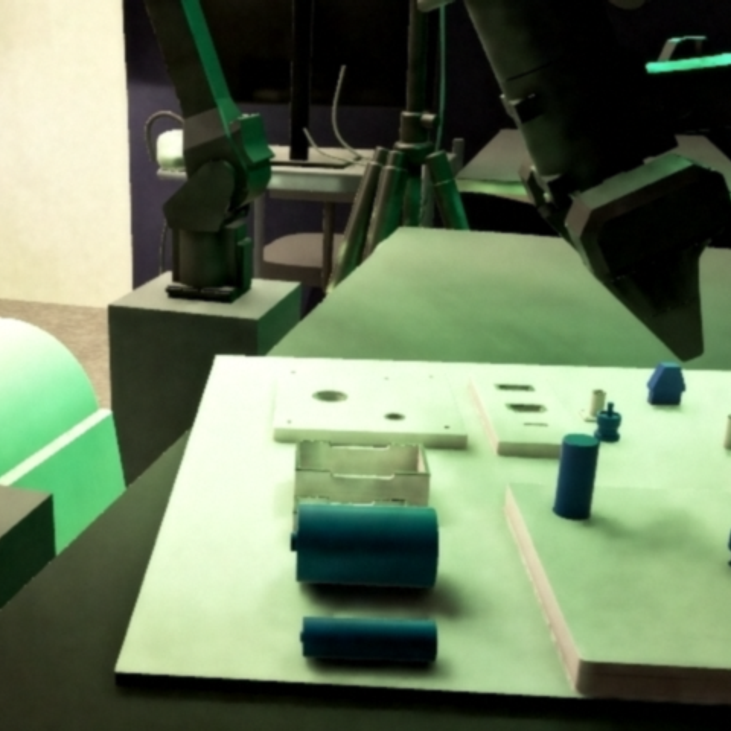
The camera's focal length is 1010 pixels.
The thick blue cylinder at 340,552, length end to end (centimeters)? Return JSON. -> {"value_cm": 6}
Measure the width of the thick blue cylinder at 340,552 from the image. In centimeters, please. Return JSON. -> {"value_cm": 3}
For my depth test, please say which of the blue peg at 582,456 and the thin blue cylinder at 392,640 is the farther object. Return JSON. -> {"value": "blue peg"}
